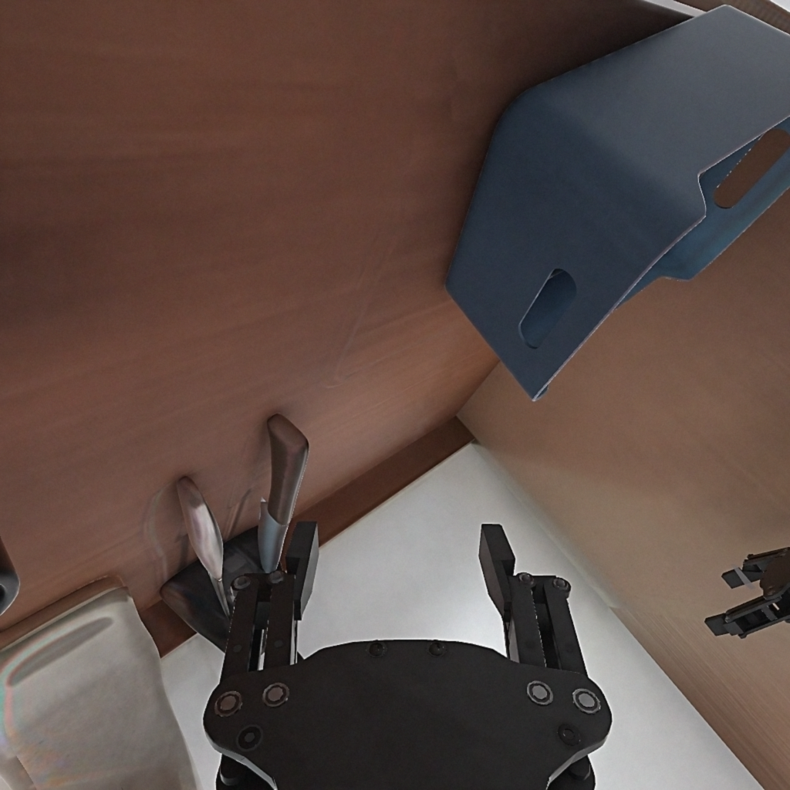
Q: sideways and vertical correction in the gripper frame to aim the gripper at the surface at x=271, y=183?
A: 4.8 centimetres to the left / 12.3 centimetres up
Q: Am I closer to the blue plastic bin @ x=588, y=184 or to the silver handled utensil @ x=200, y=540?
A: the blue plastic bin
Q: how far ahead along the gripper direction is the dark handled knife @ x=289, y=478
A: 16.9 centimetres
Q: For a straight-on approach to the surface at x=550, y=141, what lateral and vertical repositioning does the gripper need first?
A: 7.4 centimetres to the right / 14.3 centimetres up
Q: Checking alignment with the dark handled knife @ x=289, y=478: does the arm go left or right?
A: left
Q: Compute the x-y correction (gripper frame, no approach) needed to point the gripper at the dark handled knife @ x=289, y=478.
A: 7.8 centimetres to the left / 7.6 centimetres down
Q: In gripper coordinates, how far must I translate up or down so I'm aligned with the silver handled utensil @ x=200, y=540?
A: 10.3 centimetres down
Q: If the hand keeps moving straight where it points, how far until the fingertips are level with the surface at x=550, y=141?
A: 11.3 centimetres
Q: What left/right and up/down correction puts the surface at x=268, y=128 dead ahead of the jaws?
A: 4.4 centimetres to the left / 14.0 centimetres up
